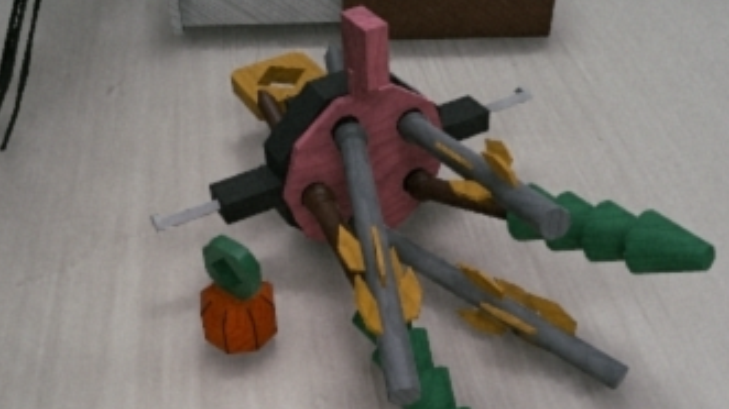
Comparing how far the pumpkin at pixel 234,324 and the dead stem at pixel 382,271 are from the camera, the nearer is the dead stem.
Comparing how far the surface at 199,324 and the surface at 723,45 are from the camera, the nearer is the surface at 199,324.
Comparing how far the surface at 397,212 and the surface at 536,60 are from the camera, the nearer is the surface at 397,212.
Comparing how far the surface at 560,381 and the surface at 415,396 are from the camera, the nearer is the surface at 415,396.
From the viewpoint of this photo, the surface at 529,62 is 52 cm away.
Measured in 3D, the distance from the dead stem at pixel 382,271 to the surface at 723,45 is 33 cm.
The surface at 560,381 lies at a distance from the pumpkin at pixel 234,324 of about 13 cm.
